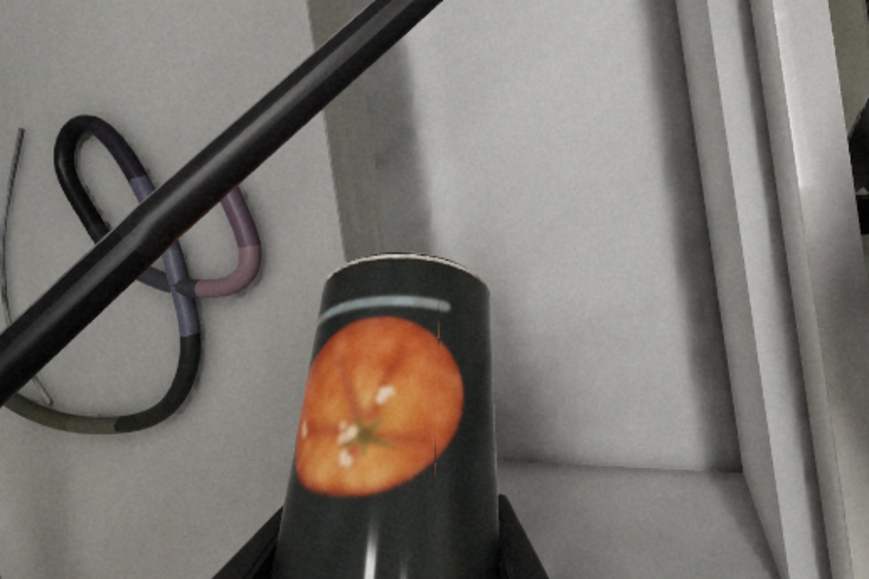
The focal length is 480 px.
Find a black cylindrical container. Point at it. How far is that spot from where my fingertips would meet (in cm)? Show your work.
Where the fingertips would meet: at (405, 523), depth ≈ 10.1 cm
Black cylindrical container: at (389, 443), depth ≈ 8.0 cm
Forward = object depth - fingertip depth = 8.0 - 10.1 = -2.1 cm
Right of the fingertips ≈ 0.0 cm
Down from the fingertips ≈ -2.6 cm
Total distance = sqrt(forward^2 + right^2 + down^2) = sqrt((-2.1)^2 + 0.0^2 + (-2.6)^2) = 3.3 cm
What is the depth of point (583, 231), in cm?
35.4
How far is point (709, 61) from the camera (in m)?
0.23
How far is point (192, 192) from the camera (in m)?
0.05
